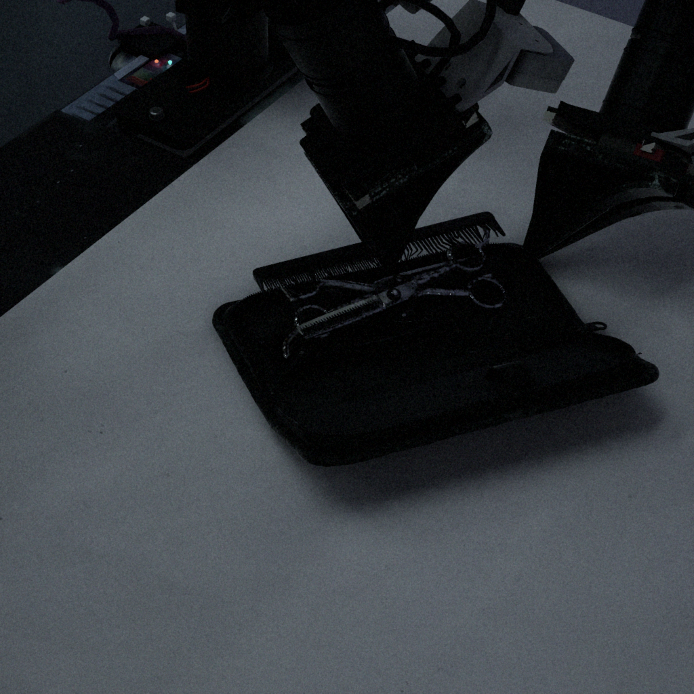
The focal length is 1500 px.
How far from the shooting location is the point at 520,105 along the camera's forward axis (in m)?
1.168

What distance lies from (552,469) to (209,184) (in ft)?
1.148

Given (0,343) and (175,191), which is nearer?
(0,343)

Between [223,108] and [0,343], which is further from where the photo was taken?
[223,108]

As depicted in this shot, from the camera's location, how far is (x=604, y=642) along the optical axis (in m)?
0.802

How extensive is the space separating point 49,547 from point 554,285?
1.223 feet

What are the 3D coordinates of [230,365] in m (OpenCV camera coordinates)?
(-0.074, 0.012, 0.948)

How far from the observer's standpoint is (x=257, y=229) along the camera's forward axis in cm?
104.8

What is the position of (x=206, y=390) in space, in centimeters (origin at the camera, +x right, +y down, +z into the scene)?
(-8.7, 2.7, 93.2)

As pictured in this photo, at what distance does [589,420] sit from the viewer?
92.2 centimetres

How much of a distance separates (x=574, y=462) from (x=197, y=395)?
233 mm

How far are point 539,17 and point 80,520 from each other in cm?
63.8

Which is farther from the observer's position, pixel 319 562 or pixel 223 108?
pixel 223 108

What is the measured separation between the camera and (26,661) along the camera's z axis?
0.783 meters

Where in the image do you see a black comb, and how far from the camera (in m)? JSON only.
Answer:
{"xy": [287, 268], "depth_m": 0.950}

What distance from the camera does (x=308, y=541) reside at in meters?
0.846

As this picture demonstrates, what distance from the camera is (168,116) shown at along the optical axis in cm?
112.0

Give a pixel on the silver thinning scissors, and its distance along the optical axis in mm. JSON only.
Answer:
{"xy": [341, 320], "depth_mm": 946}

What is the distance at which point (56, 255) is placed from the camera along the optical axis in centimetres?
102.7
